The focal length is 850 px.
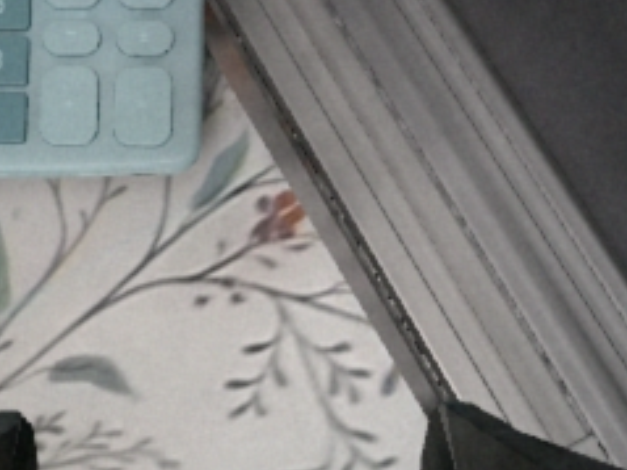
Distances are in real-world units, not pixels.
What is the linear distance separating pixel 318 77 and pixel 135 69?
0.232ft

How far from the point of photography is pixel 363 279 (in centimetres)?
33.5

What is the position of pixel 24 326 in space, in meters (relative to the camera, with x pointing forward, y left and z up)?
(0.243, 0.086, -0.027)

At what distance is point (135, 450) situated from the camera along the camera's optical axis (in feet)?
0.791

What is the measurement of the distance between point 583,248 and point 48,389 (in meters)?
0.189

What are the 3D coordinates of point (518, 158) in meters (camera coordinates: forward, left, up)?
(0.319, -0.073, 0.029)

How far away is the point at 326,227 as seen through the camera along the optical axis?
337mm

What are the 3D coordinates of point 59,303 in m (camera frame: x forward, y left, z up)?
(0.245, 0.076, -0.020)

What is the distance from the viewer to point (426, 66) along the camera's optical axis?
1.042 ft

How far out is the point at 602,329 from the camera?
309 millimetres

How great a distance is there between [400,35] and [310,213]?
0.077m

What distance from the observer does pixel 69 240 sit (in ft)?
0.814

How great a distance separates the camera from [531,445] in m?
0.077

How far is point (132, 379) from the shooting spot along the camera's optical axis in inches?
9.60

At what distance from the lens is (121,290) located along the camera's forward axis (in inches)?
9.73
